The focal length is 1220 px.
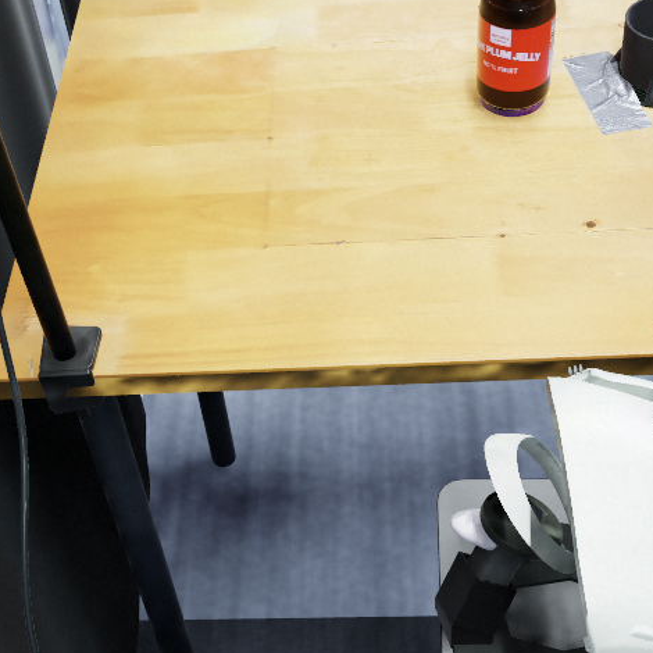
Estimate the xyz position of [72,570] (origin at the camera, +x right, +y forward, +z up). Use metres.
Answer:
(-0.307, 1.464, -0.296)

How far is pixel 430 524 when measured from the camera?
189.7 cm

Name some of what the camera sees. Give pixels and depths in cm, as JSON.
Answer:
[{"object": "white vr headset", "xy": [650, 582], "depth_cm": 63.5}]

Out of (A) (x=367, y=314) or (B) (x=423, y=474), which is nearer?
(A) (x=367, y=314)

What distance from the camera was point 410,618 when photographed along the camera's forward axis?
1.79 m

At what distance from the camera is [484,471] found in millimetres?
1957

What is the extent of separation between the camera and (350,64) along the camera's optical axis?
127.0cm

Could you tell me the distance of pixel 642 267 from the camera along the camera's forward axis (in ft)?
3.44

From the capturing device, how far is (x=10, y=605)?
1.20m

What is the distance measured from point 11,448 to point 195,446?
0.79m

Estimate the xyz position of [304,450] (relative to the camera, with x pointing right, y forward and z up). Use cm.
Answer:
(-3.6, 200.6, -20.5)

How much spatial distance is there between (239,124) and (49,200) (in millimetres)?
206

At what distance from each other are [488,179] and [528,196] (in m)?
0.04

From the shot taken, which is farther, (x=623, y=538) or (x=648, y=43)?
(x=648, y=43)

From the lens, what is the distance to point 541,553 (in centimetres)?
75.3

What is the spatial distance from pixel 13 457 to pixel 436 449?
90.1 centimetres

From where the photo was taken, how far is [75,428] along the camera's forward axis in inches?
58.66

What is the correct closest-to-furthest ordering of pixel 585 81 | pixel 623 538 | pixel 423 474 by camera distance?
1. pixel 623 538
2. pixel 585 81
3. pixel 423 474
